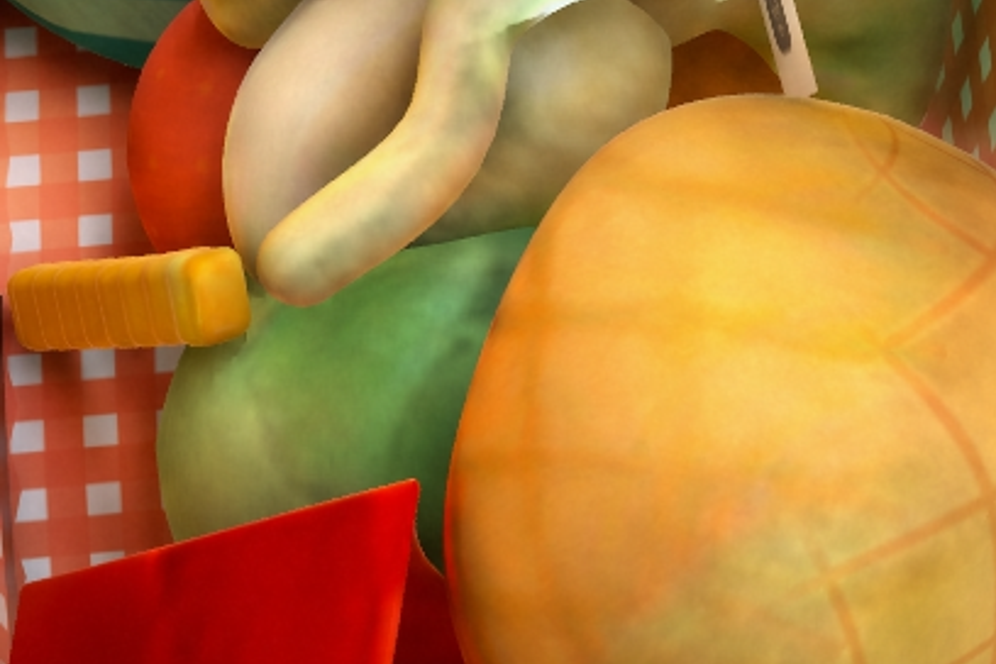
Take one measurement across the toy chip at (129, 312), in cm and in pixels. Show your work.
Real size ≈ 1.3 cm
Endpoints: (124, 256), (133, 346)
Apparent size = √((133 − 124)² + (346 − 256)²) = 90 px
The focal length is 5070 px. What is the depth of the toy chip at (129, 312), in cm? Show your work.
Depth = focal length × real size ÷ apparent size = 5070 × 1.3 ÷ 90 = 73.2 cm
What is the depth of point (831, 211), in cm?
61.7
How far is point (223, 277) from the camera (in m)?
0.669
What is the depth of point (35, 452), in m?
0.727
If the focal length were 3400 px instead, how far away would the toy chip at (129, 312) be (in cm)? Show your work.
Depth = focal length × real size ÷ apparent size = 3400 × 1.3 ÷ 90 = 49.1 cm
